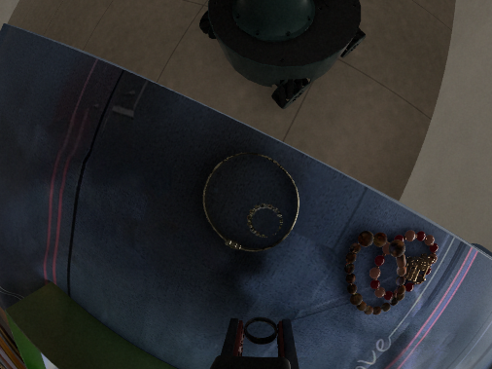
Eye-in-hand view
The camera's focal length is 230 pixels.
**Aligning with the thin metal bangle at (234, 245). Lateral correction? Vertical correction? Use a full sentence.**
Depth aside, aligning with the thin metal bangle needs a move of 0.6in to the left and 2.2in up.

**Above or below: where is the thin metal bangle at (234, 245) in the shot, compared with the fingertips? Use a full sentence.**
In the shot, the thin metal bangle at (234, 245) is above the fingertips.

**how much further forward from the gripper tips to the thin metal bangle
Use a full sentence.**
The gripper's remaining advance to be level with the thin metal bangle is 0.6in.

